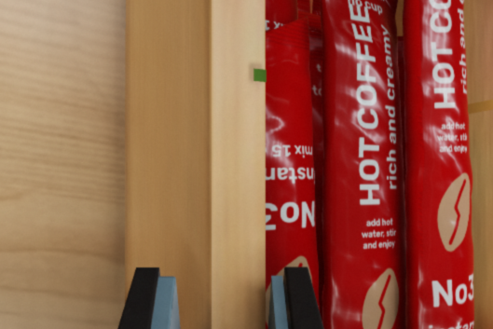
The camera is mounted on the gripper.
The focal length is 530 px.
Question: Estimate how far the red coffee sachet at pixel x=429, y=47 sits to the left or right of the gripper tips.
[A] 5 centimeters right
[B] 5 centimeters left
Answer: A

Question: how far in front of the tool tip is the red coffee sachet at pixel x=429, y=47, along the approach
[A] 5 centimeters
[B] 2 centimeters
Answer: A

